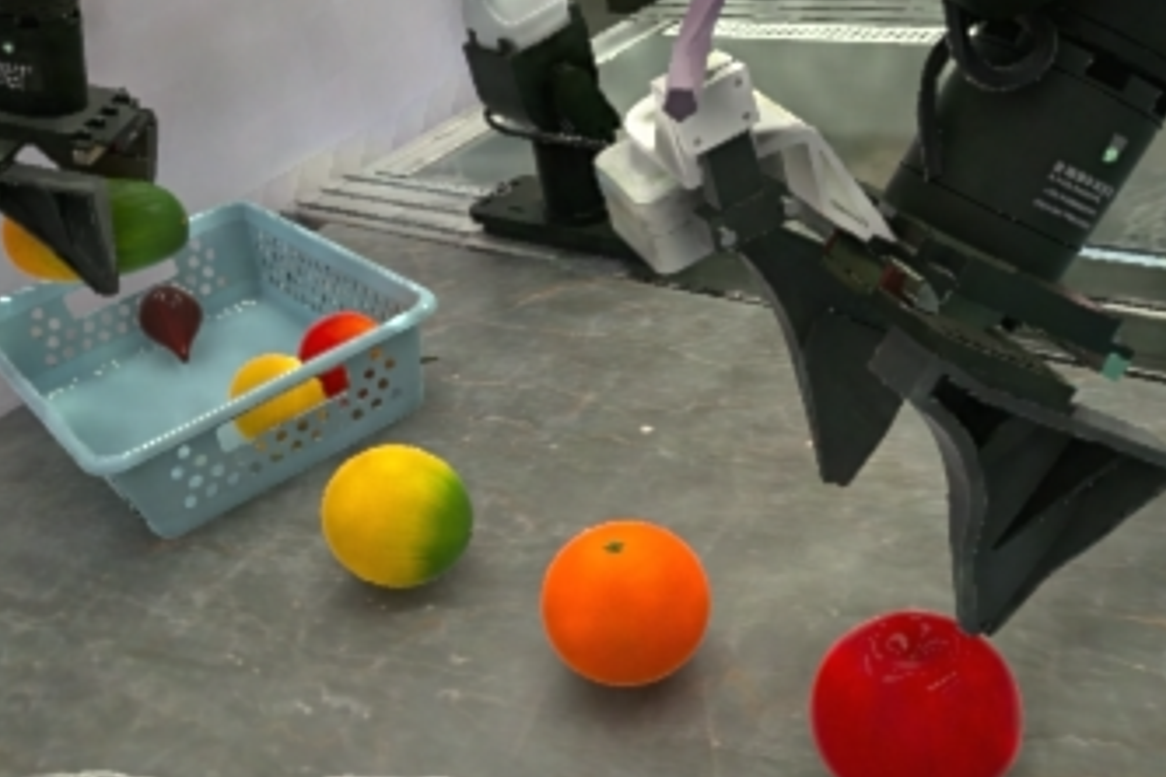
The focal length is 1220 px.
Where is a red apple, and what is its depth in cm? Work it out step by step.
Position in the image: (898, 712)
Edge pixels: (809, 712), (1021, 712)
Span in pixels = 1021 − 809 = 212 px
Real span ≈ 7.6 cm
Depth = focal length × real span ÷ span in pixels = 1220 × 7.6 ÷ 212 = 43.7 cm
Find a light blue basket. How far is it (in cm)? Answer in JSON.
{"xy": [152, 460], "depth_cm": 68.6}
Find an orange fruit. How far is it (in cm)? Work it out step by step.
Position in the image: (600, 586)
Edge pixels: (543, 603), (710, 603)
Span in pixels = 710 − 543 = 167 px
Real span ≈ 7.3 cm
Depth = focal length × real span ÷ span in pixels = 1220 × 7.3 ÷ 167 = 53.3 cm
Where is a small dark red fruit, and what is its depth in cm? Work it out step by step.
Position in the image: (176, 327)
Edge pixels: (140, 298), (198, 334)
Span in pixels = √((198 − 140)² + (334 − 298)²) = 68 px
Real span ≈ 4.9 cm
Depth = focal length × real span ÷ span in pixels = 1220 × 4.9 ÷ 68 = 87.9 cm
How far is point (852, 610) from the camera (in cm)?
56.9
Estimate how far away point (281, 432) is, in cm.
75.0
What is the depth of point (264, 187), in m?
1.114
